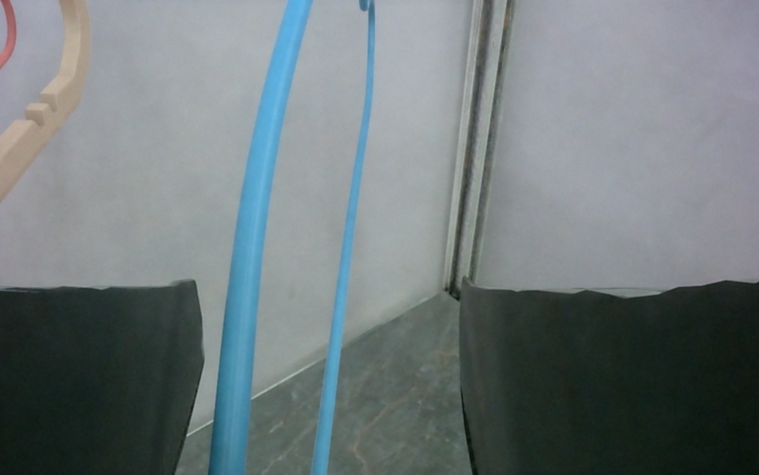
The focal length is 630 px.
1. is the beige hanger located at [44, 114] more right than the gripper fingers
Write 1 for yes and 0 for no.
0
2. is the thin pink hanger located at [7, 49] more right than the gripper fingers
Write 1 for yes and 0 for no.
0
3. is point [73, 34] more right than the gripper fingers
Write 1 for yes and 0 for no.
0
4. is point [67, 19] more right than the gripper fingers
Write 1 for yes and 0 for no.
0
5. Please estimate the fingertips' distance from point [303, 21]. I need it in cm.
3.7 cm.
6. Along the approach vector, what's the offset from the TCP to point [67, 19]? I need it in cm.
22.4 cm.
